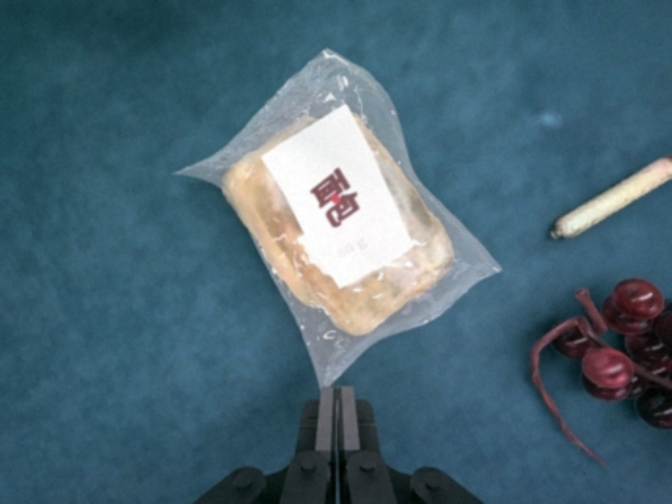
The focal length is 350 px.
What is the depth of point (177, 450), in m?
0.204
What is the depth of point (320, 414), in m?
0.128
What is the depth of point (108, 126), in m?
0.208
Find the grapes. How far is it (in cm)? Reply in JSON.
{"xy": [645, 341], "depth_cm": 18.7}
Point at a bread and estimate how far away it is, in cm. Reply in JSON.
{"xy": [389, 250], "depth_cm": 15.4}
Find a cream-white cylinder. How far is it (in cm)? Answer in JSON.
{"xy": [637, 185], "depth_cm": 19.3}
